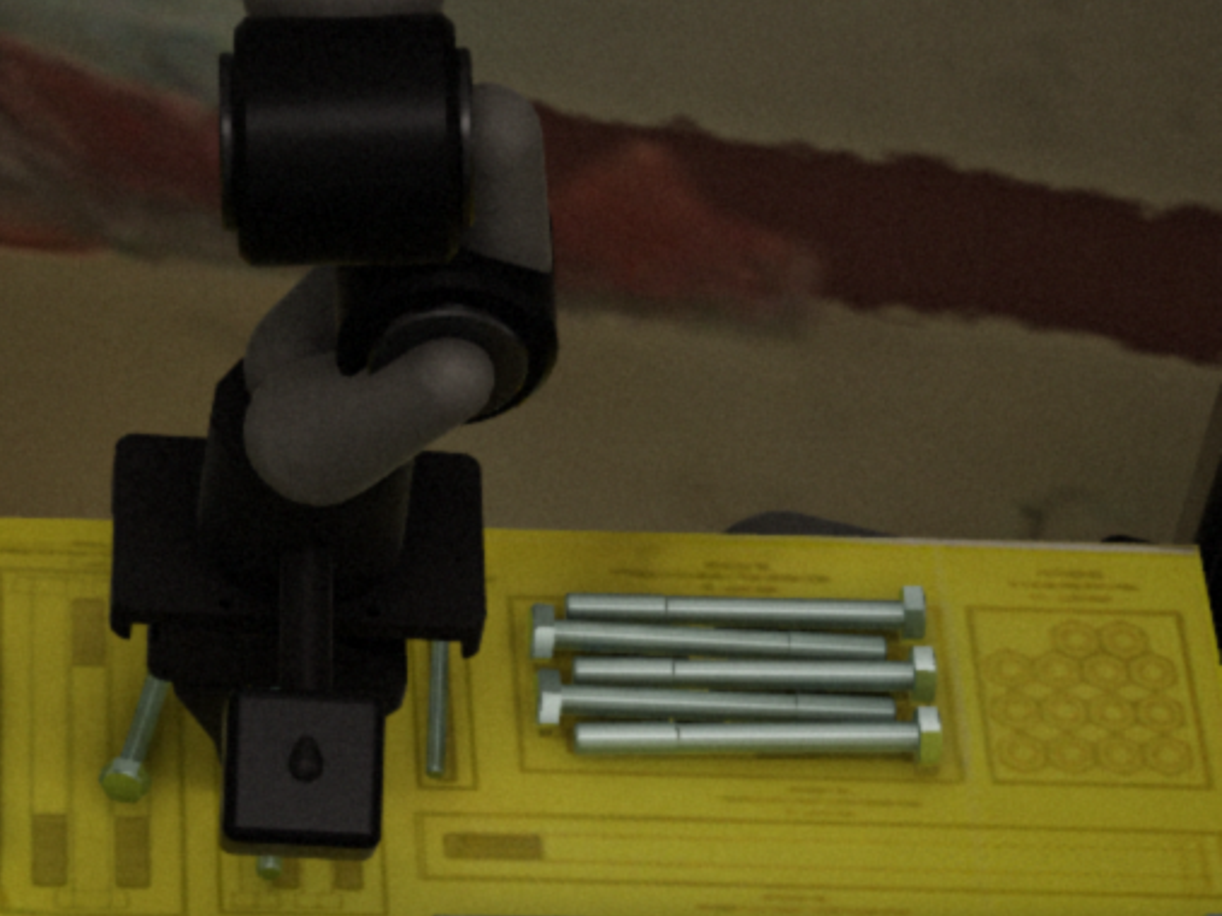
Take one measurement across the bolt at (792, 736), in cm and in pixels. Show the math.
Actual span ≈ 10.7 cm
Endpoints: (574, 736), (941, 736)
Span in the image = 941 - 574 = 367 px
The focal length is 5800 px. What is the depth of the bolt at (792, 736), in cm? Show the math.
Distance from the camera = focal length * actual span / span in the image = 5800 * 10.7 / 367 = 169.1 cm
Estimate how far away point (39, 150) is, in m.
2.873
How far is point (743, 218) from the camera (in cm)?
288.8
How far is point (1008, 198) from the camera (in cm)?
291.5
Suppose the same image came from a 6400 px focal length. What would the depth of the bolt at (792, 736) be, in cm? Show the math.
Distance from the camera = focal length * actual span / span in the image = 6400 * 10.7 / 367 = 186.6 cm
